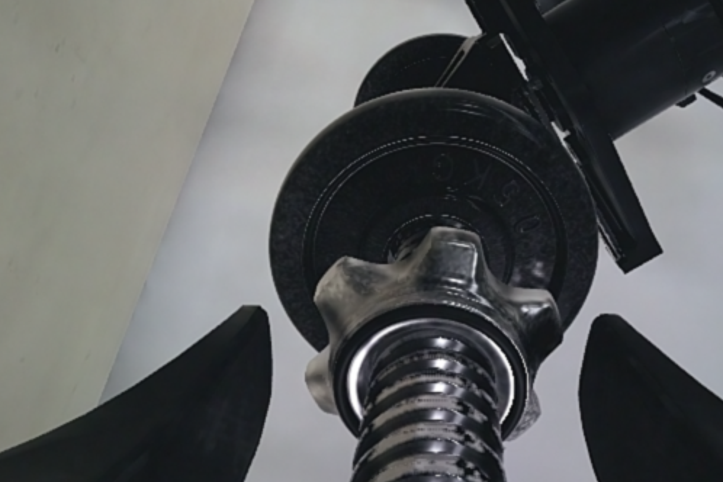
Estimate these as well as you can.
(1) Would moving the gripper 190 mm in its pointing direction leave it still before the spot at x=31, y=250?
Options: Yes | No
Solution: Yes
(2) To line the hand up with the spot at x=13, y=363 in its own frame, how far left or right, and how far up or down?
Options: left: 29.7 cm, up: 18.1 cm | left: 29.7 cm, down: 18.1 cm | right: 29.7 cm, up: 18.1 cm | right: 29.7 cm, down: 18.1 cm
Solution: left: 29.7 cm, down: 18.1 cm
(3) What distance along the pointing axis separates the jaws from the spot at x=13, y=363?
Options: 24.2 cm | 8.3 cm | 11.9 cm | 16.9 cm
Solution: 24.2 cm
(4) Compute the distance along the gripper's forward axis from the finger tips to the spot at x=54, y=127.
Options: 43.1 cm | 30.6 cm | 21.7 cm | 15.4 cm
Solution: 30.6 cm
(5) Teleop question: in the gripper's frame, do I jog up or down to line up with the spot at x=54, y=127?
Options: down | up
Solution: down
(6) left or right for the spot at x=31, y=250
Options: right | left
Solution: left
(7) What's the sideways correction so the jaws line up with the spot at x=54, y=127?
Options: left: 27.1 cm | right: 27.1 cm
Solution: left: 27.1 cm
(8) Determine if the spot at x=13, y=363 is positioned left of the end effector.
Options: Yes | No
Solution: Yes
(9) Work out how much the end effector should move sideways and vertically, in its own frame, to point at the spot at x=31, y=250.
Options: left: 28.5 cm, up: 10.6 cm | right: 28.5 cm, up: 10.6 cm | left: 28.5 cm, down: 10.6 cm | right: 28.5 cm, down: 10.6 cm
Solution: left: 28.5 cm, down: 10.6 cm
